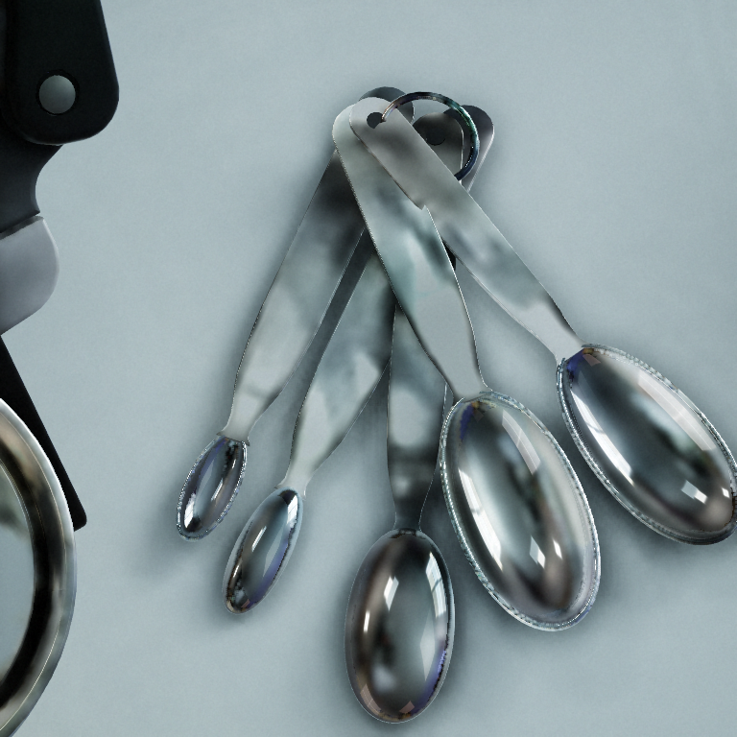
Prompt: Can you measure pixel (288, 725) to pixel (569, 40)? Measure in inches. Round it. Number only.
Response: 7

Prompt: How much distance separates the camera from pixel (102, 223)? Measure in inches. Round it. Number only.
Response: 24

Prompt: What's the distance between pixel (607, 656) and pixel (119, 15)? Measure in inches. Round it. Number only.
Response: 7

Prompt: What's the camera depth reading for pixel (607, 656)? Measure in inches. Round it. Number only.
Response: 23

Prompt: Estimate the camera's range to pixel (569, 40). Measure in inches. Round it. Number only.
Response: 25

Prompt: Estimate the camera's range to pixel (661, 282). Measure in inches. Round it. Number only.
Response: 24

